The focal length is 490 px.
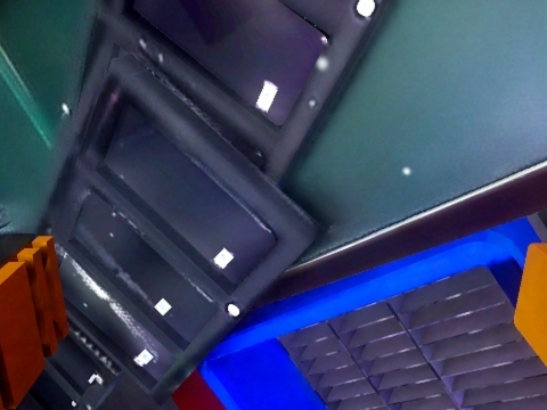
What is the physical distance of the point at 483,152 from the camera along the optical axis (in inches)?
12.51

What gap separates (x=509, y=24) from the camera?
0.932 ft

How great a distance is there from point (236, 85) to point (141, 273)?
0.714 feet

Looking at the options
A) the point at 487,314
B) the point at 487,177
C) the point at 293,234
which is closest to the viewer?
the point at 487,177

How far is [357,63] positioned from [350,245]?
14.6 centimetres

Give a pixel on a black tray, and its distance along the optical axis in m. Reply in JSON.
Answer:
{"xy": [287, 220], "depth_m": 0.358}

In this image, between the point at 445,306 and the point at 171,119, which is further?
the point at 445,306

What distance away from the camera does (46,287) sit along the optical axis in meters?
0.07

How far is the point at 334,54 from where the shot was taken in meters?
0.32

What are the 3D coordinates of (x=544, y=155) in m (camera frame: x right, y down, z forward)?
(0.170, -0.031, 0.300)

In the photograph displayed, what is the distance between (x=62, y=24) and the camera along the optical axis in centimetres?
47.8

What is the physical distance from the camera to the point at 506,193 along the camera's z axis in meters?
0.33

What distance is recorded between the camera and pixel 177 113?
14.67 inches

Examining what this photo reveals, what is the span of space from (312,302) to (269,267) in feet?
0.30

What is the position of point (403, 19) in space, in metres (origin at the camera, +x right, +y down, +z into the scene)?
(0.085, -0.120, 0.314)

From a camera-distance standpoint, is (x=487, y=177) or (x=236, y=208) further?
(x=236, y=208)

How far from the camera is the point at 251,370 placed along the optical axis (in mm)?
616

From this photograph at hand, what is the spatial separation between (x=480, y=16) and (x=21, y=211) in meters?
0.59
